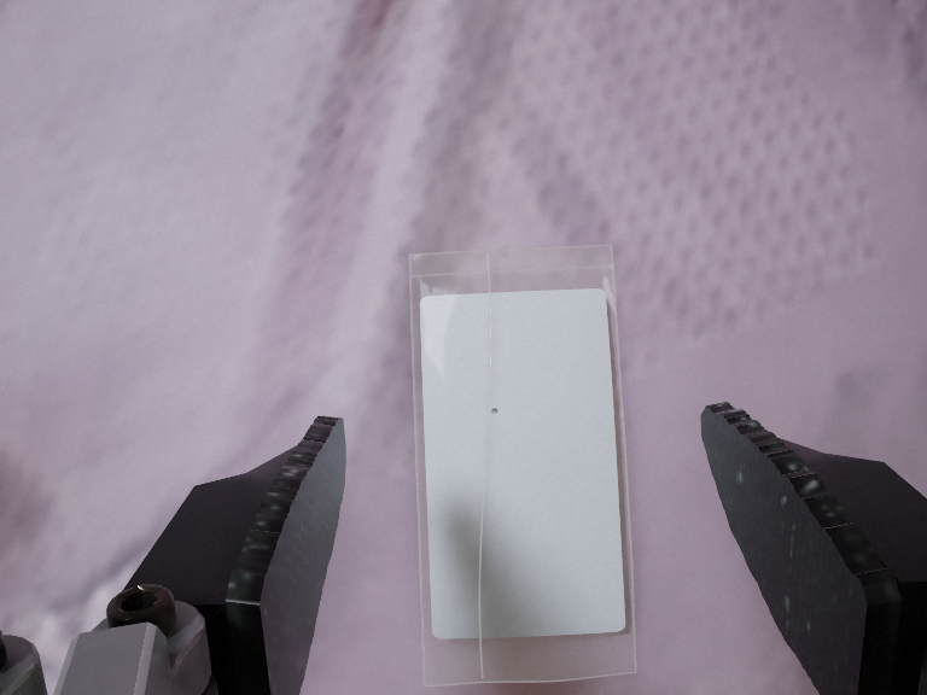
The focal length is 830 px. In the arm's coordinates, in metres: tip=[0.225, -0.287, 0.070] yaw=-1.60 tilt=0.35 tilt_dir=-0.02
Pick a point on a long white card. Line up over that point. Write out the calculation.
Long white card: pixel (513, 589)
Spot straight below the gripper: (509, 430)
Error right in the image ≈ -0.001 m
Error up in the image ≈ -0.032 m
Image right, in the arm's axes = (cos(yaw), sin(yaw)) = (cos(-1.60), sin(-1.60)) = (-0.029, -1.000)
Image up, in the arm's axes = (-sin(yaw), cos(yaw)) = (1.000, -0.029)
Move = error right * image right + error up * image up = -0.001 * (-0.029, -1.000) + (-0.032) * (1.000, -0.029) = (-0.032, 0.002) m
Goal = tip + move = (0.225, -0.287) + (-0.032, 0.002) = (0.193, -0.285) m
Distance to move = sqrt((-0.032)^2 + 0.002^2) = 0.032 m
Lined up before moving (within 0.02 m)? 0.032 >= 0.02, so no
